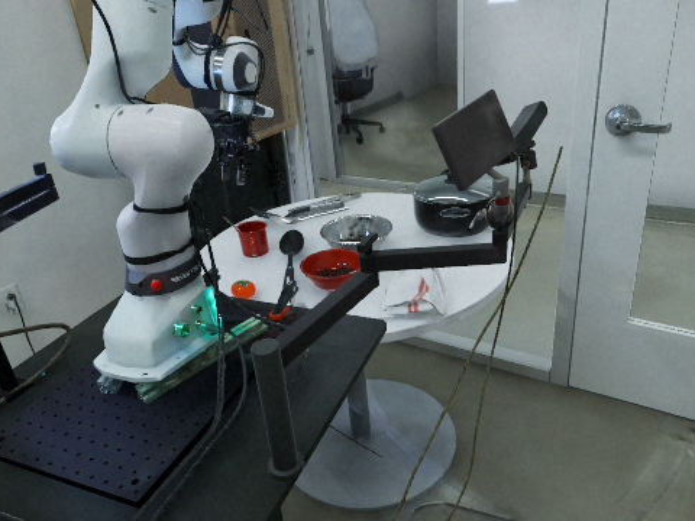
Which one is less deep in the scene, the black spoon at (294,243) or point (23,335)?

the black spoon at (294,243)

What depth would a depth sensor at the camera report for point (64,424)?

0.86m

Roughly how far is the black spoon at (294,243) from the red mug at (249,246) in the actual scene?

0.13m

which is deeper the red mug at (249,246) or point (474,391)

point (474,391)

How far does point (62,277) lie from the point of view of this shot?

2.30m

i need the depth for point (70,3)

2.13m

